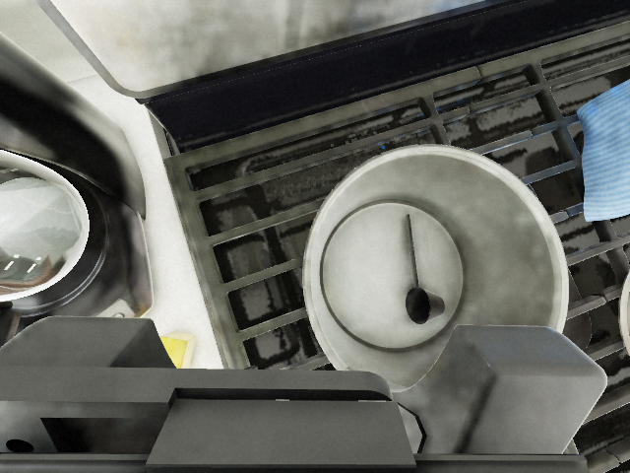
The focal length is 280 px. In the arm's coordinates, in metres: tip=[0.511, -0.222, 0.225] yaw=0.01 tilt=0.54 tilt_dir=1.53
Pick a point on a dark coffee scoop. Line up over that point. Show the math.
Dark coffee scoop: pixel (418, 302)
Going straight down, the gripper lands at: (297, 316)
Error right in the picture ≈ 0.123 m
Error up in the picture ≈ 0.026 m
Picture right, in the arm's axes = (cos(yaw), sin(yaw)) = (cos(0.01), sin(0.01)) = (1.000, 0.010)
Picture up, in the arm's axes = (-sin(yaw), cos(yaw)) = (-0.010, 1.000)
Move = error right · picture right + error up · picture up = 0.123 · (1.000, 0.010) + 0.026 · (-0.010, 1.000) = (0.123, 0.027) m
Goal = tip + move = (0.511, -0.222) + (0.123, 0.027) = (0.634, -0.195) m
Length of the move = √(0.123² + 0.027²) = 0.126 m
Lined up already (within 0.02 m)? 0.126 ≥ 0.02, so no
